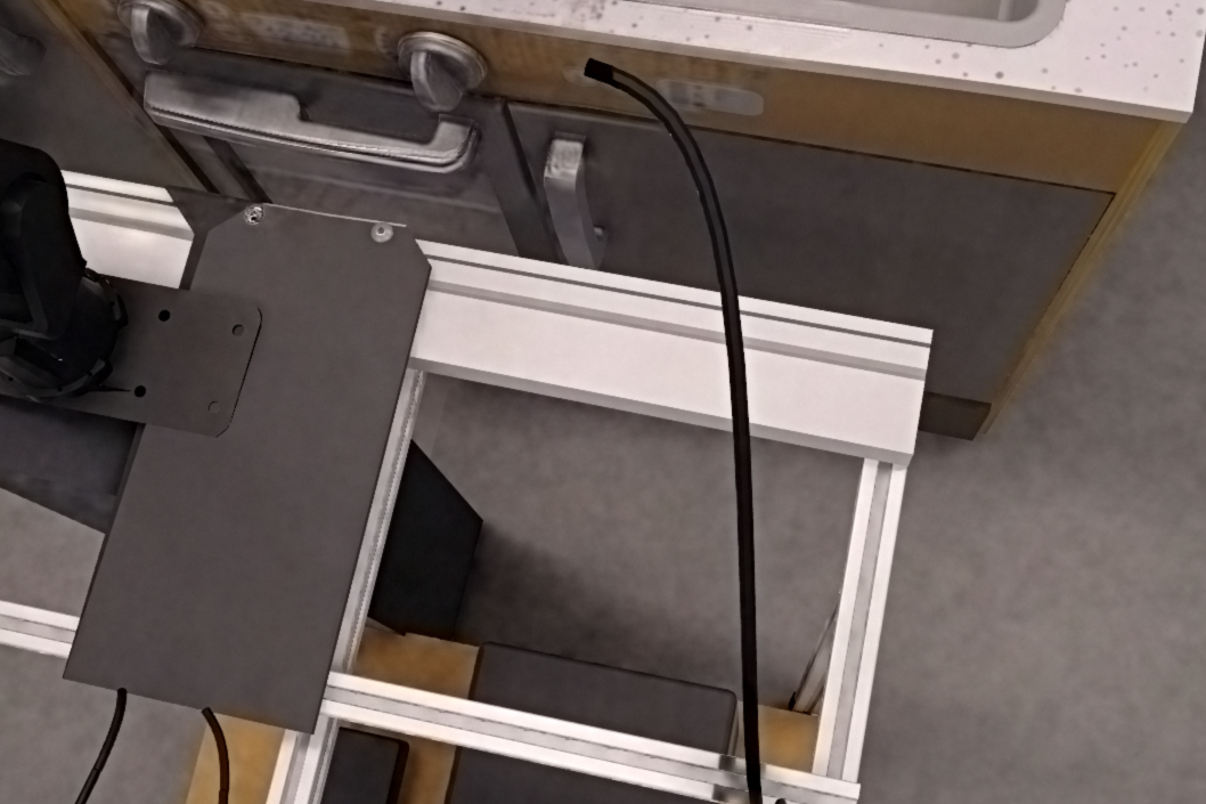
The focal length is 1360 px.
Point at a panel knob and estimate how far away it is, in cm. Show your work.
Location: (445, 83)
Endpoints: (414, 90), (458, 49)
Apparent size = sqrt((458 - 414)^2 + (90 - 49)^2) = 60 px
True size: about 3.6 cm
Depth = focal length * true size / apparent size = 1360 * 3.6 / 60 = 81.6 cm
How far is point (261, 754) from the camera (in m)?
1.141
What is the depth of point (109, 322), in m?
0.662
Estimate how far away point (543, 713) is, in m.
0.812
